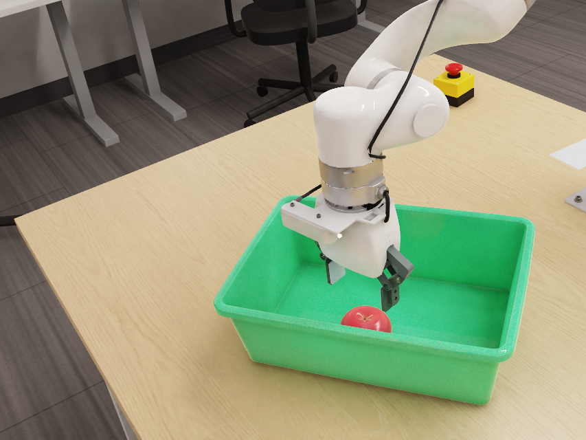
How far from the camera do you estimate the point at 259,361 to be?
1084mm

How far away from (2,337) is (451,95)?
5.285 ft

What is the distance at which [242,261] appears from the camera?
1.087 meters

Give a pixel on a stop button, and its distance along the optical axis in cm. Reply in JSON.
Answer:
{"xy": [457, 82], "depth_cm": 165.4}

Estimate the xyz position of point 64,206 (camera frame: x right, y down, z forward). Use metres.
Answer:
(-0.480, -0.028, 1.531)

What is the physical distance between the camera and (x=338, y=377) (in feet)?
3.406

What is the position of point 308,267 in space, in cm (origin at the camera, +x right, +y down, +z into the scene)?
(2.6, 8.1, 125.8)

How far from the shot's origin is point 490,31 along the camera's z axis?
2.842ft

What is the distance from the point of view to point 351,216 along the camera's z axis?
88.7 cm

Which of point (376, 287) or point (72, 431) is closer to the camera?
point (376, 287)

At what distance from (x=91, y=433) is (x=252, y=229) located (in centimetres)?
94.9

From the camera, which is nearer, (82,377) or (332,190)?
(332,190)

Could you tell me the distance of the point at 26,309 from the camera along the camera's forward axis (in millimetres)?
2459

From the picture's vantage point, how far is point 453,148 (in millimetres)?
1531

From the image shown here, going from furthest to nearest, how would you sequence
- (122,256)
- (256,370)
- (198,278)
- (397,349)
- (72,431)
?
(72,431)
(122,256)
(198,278)
(256,370)
(397,349)

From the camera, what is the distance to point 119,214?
1.480 metres

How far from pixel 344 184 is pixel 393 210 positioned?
0.269 ft

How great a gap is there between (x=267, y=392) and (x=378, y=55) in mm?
490
